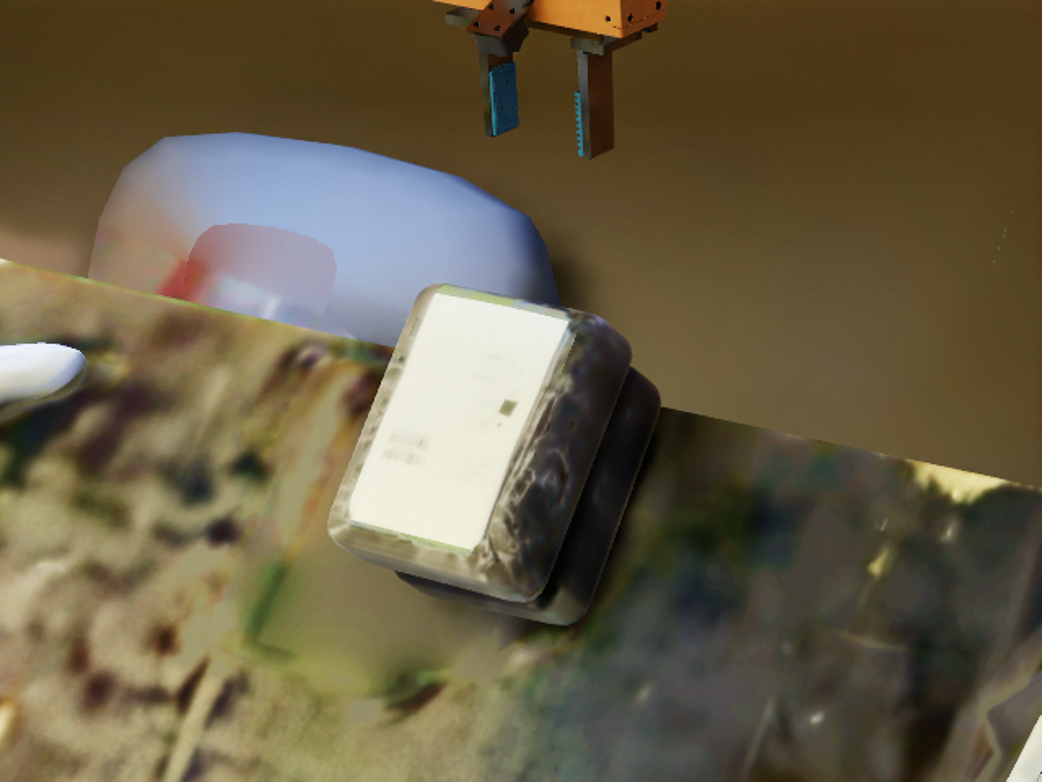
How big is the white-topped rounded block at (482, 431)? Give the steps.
Real span ~ 18.2 cm
Endpoints: (426, 578), (532, 301)
Span in the image = sqrt((532 - 426)**2 + (578 - 301)**2) = 297 px
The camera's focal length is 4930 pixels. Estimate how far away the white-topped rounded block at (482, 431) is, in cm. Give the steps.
Depth = focal length * real span / span in the image = 4930 * 18.2 / 297 = 302.1 cm
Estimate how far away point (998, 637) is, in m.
2.881
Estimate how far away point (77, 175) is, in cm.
448.9
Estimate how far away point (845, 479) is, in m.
2.981
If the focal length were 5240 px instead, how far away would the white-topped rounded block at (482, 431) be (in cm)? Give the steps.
Depth = focal length * real span / span in the image = 5240 * 18.2 / 297 = 321.1 cm
